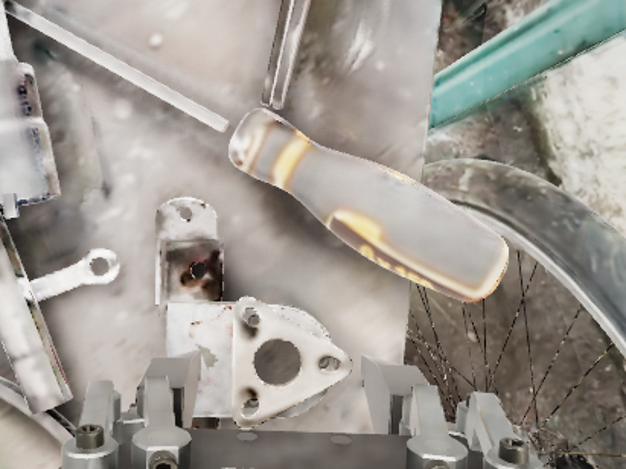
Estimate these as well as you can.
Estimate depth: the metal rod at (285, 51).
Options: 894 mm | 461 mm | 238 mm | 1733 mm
238 mm
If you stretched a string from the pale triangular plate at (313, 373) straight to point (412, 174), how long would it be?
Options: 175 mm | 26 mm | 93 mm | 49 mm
93 mm
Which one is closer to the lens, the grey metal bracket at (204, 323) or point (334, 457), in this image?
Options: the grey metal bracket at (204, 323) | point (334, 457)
point (334, 457)
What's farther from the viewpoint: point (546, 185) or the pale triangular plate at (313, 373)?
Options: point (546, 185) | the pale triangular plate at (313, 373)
point (546, 185)
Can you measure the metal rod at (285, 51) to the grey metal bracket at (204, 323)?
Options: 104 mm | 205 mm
104 mm
